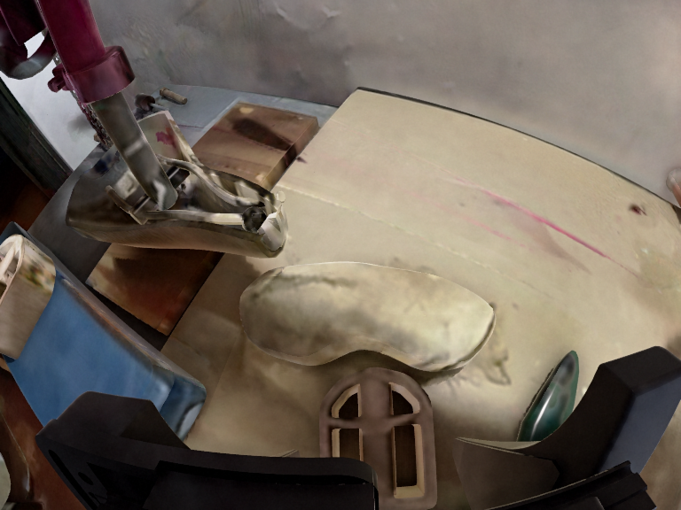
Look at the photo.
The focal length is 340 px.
how far left or right do the fingers have to go to be in line with the spot at pixel x=153, y=315
A rough figure will do. Answer: Left 16cm.
to point at the brownish-pink pedal located at x=374, y=406 how must the gripper move in left right and up down
A rough figure will do. Answer: Left 0cm; up 1cm.
What's the distance between the gripper's fingertips and the spot at pixel x=654, y=237? A rough figure will do. Answer: Around 31cm.
Would a move to the left bring the gripper in line with the spot at pixel x=519, y=395? True or false? Answer: False.
